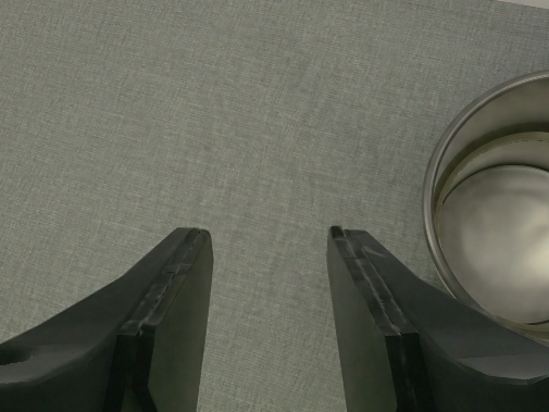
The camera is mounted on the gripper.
Is the spot at pixel (x=274, y=95) less than 16 centimetres out from the lens? Answer: no
How far away from the viewer does the spot at pixel (x=5, y=259) sit? Answer: 29.0 centimetres
How much more distant than the spot at pixel (x=173, y=247) is the spot at pixel (x=35, y=8)? Answer: 18.0 centimetres
Between the spot at pixel (x=94, y=325) and the spot at pixel (x=98, y=169), which is nearer the lens? Answer: the spot at pixel (x=94, y=325)
